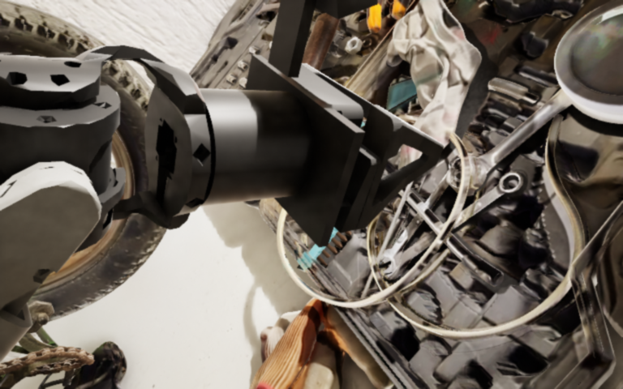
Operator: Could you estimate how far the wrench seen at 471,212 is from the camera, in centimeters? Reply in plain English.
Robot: The distance from the camera to the wrench seen at 471,212 is 38.9cm.
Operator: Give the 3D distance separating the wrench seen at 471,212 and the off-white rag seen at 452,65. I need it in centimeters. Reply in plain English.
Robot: A straight line from the wrench seen at 471,212 to the off-white rag seen at 452,65 would be 13.1cm long.
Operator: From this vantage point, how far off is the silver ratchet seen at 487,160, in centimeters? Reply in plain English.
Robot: The scene depth at the silver ratchet seen at 487,160 is 40.0cm.
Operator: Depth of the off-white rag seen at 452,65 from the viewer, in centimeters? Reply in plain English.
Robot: The distance between the camera and the off-white rag seen at 452,65 comes out to 42.5cm.
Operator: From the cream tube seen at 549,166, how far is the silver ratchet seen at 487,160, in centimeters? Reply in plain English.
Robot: A straight line from the cream tube seen at 549,166 to the silver ratchet seen at 487,160 would be 4.9cm long.
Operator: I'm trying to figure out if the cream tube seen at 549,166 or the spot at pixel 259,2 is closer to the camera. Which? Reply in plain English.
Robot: Between the cream tube seen at 549,166 and the spot at pixel 259,2, the one that comes first in depth is the cream tube seen at 549,166.
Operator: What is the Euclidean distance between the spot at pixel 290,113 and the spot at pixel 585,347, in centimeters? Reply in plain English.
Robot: As the crow flies, the spot at pixel 290,113 to the spot at pixel 585,347 is 23.3cm.
